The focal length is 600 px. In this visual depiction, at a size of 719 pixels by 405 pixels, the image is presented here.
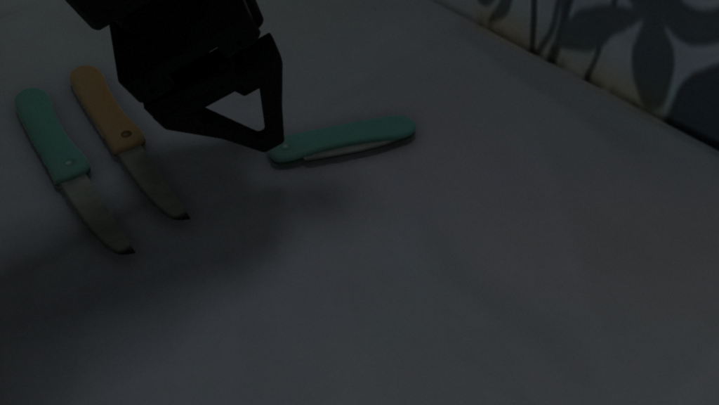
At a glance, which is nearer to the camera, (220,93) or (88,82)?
(220,93)

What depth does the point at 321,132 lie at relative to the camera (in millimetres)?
394

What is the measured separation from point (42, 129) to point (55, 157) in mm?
30

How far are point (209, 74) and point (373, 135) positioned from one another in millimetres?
138

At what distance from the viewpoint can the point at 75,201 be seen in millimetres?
350

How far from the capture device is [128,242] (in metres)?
0.331

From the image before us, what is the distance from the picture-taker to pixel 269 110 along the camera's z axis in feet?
1.054

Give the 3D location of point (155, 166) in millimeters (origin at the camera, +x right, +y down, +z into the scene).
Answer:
(-126, -22, 371)

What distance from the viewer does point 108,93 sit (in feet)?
1.352

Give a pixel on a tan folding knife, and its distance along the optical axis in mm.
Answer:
[95, 89], 414 mm

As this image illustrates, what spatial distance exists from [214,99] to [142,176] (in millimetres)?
106

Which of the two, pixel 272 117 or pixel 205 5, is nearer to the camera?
pixel 205 5

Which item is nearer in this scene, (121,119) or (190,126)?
(190,126)

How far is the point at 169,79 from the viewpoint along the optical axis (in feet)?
0.879

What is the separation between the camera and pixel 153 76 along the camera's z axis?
26.3cm

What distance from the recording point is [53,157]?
0.368 meters

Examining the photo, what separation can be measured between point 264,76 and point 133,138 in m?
0.138

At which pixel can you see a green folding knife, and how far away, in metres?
(306, 148), 0.383 metres

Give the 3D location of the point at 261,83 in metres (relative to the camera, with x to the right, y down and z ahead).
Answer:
(-0.048, -0.058, 0.292)
